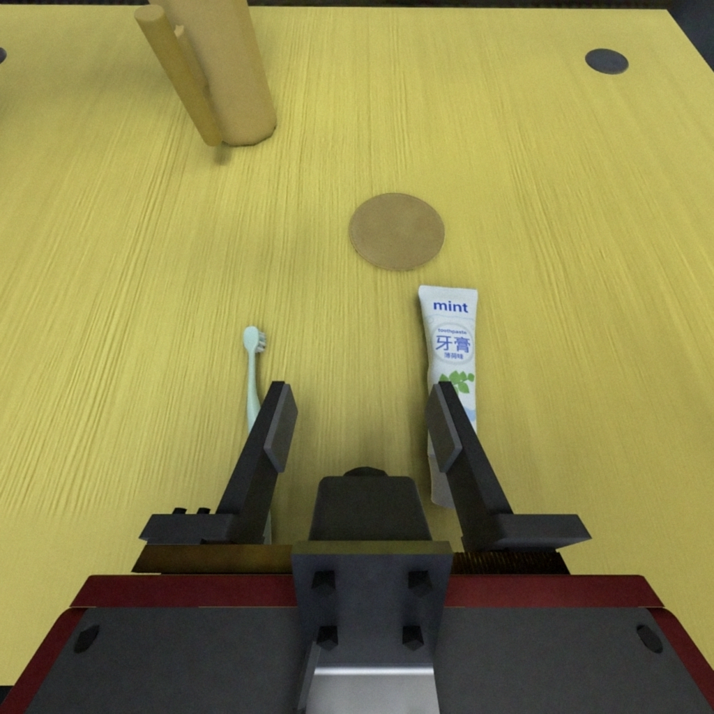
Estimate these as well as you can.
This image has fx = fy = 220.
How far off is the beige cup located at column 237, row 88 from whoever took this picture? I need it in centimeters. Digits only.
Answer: 22.3
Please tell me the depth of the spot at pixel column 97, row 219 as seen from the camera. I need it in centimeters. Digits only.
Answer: 23.6
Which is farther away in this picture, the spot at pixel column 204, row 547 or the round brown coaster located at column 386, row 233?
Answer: round brown coaster located at column 386, row 233
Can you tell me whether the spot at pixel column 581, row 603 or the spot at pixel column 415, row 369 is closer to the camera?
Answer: spot at pixel column 581, row 603
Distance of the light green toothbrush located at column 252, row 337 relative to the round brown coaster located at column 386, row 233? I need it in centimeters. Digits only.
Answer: 16.8
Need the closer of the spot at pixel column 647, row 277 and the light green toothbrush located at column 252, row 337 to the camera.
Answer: light green toothbrush located at column 252, row 337
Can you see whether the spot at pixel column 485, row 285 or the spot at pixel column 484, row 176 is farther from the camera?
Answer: spot at pixel column 484, row 176
